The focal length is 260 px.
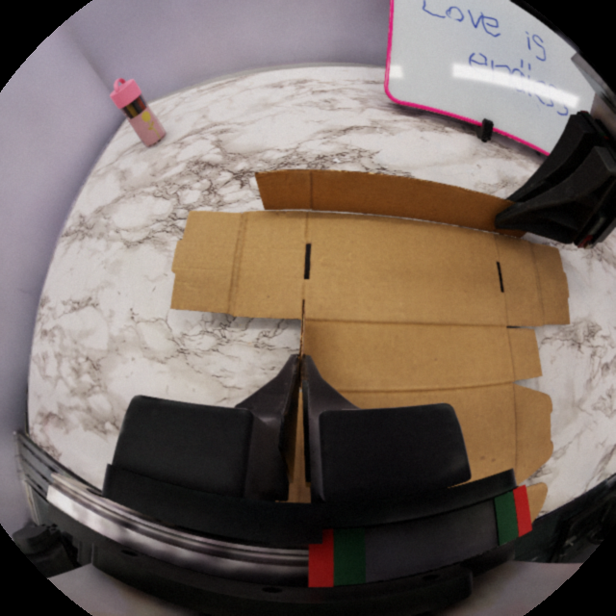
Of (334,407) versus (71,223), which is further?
(71,223)

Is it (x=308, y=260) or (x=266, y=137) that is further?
(x=266, y=137)

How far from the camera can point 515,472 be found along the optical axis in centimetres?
12.9

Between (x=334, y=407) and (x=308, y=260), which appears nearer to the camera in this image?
(x=334, y=407)

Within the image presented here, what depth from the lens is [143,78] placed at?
0.335 metres

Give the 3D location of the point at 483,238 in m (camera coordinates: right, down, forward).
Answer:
(0.164, -0.065, 0.198)

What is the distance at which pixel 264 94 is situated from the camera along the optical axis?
1.053 feet

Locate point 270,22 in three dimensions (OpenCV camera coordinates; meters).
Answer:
(-0.068, -0.527, 0.264)

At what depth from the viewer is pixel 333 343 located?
178mm

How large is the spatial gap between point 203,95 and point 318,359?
0.516 meters

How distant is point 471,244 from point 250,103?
1.241 feet

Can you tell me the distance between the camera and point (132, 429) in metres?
0.029

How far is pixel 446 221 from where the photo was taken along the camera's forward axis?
0.197m

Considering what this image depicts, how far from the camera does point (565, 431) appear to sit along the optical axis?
15.2 centimetres

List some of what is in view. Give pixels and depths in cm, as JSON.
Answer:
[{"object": "small bottle", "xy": [141, 112], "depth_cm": 24.9}]

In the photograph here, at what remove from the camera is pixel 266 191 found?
177mm

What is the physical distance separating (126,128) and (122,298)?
0.430 metres

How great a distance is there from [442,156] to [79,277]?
50.2cm
